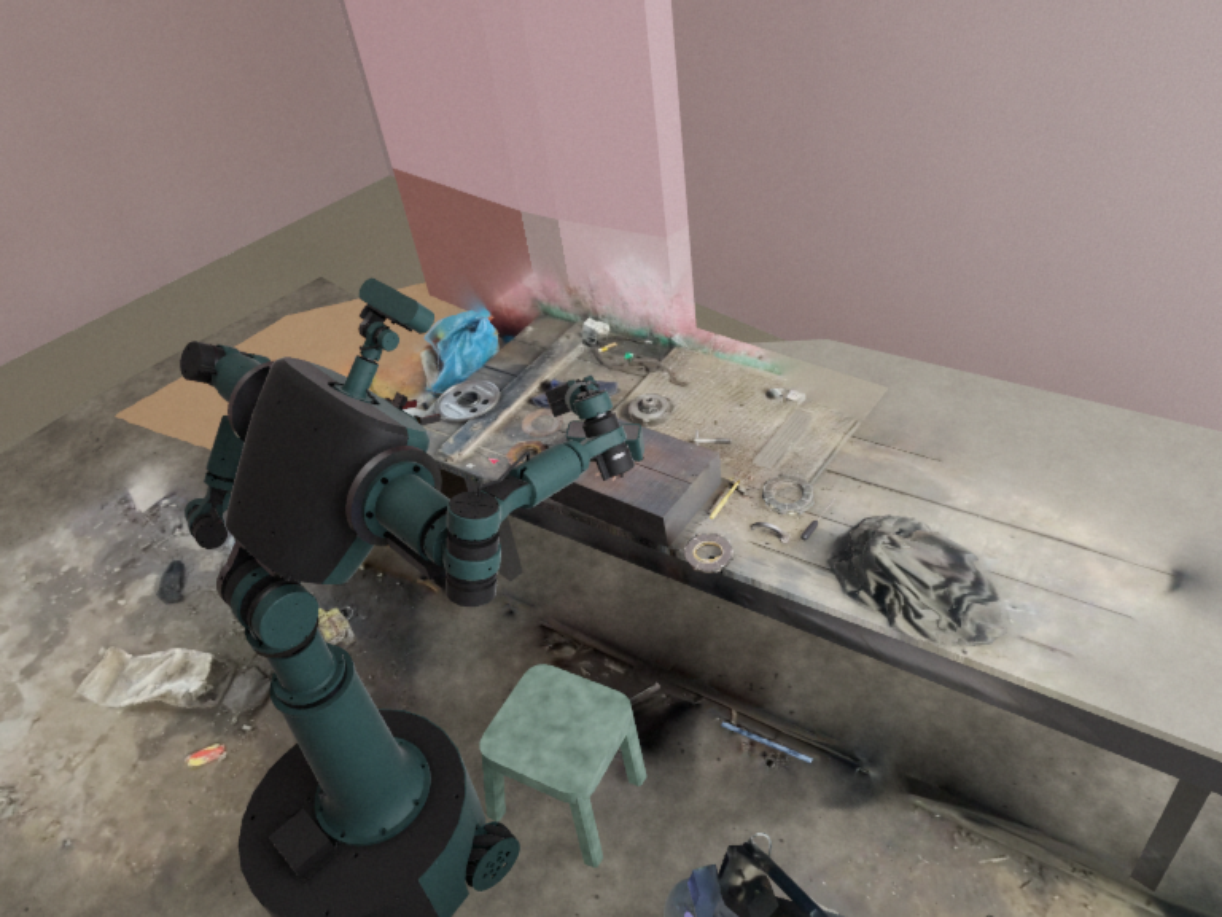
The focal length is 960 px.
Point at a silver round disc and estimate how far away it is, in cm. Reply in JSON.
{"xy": [454, 411], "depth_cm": 249.9}
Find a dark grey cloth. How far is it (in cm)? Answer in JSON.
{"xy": [898, 586], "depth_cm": 187.5}
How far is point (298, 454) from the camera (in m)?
1.530
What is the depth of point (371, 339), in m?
1.583
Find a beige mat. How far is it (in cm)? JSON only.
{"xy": [729, 370], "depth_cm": 250.1}
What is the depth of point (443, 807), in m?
2.032
